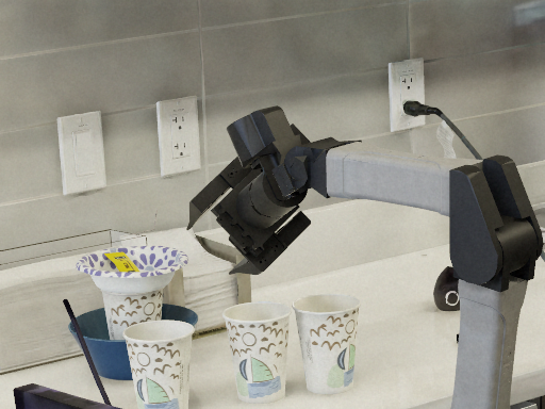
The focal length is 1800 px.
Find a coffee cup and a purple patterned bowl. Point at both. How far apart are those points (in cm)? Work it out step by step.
Coffee cup: at (325, 349), depth ≈ 228.3 cm
Purple patterned bowl: at (106, 274), depth ≈ 234.6 cm
Gap in the image plane ≈ 29.8 cm
Depth gap = 234.6 − 228.3 = 6.3 cm
Total distance = √(gap in the image plane² + depth gap²) = √(29.8² + 6.3²) = 30.5 cm
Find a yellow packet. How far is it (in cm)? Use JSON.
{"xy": [122, 260], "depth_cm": 243.5}
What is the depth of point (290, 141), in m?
2.120
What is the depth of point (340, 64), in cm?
285.8
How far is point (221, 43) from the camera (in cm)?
272.4
